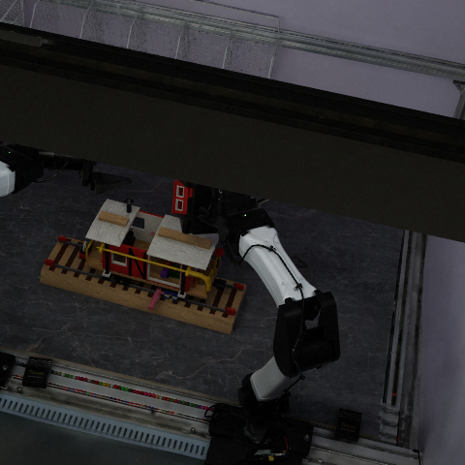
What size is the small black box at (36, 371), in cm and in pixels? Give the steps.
Actual span: about 4.9 cm
Opposite edges: (25, 370), (50, 373)
Span in pixels = sqrt((50 - 25)^2 + (373 - 370)^2) = 25 px
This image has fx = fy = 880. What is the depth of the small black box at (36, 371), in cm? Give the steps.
Distance from the camera = focal length * actual span / span in pixels = 880 * 4.9 / 25 = 172.5 cm
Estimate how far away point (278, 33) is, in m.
1.974
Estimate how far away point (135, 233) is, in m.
1.904
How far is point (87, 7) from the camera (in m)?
2.005
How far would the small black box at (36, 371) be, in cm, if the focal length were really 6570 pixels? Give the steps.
Distance from the camera = focal length * actual span / span in pixels = 6570 * 4.9 / 25 = 1287.7 cm
